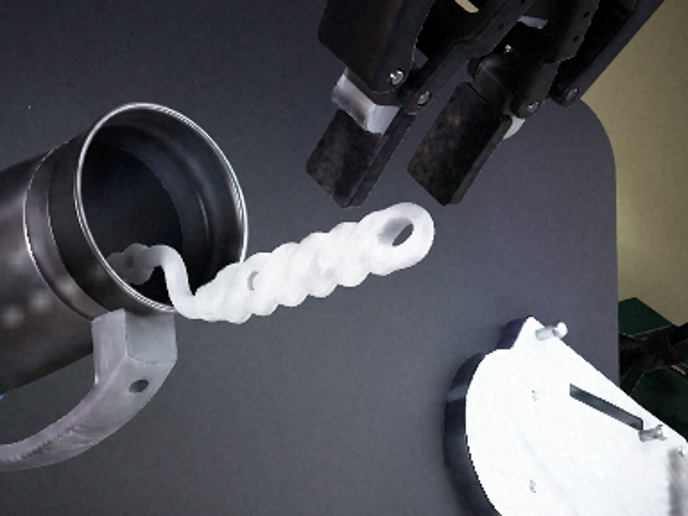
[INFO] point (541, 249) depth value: 1124 millimetres
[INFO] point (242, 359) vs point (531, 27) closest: point (531, 27)
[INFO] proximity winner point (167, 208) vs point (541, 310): point (167, 208)
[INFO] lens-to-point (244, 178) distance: 906 millimetres
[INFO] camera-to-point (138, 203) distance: 607 millimetres
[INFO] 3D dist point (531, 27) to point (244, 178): 482 millimetres
